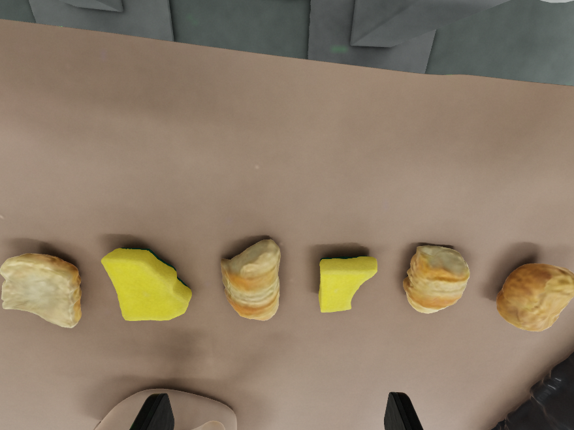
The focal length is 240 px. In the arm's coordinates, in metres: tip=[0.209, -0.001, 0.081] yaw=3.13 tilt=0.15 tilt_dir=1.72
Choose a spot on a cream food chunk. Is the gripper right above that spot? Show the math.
Cream food chunk: pixel (47, 275)
Going straight down, the gripper lands at: (283, 226)
Offset right in the picture ≈ -0.216 m
Offset up in the picture ≈ -0.035 m
Picture right, in the arm's axes = (cos(yaw), sin(yaw)) = (cos(3.13), sin(3.13)) = (-1.000, 0.012)
Picture up, in the arm's axes = (-sin(yaw), cos(yaw)) = (-0.012, -1.000)
Move = offset right × picture right + offset up × picture up = -0.216 × (-1.000, 0.012) + (-0.035) × (-0.012, -1.000) = (0.216, 0.032) m
Target = tip + move = (0.209, -0.001) + (0.216, 0.032) = (0.425, 0.031) m
Distance to move = √(0.216² + 0.032²) = 0.218 m
Lined up (within 0.02 m)? 0.218 ≥ 0.02, so no
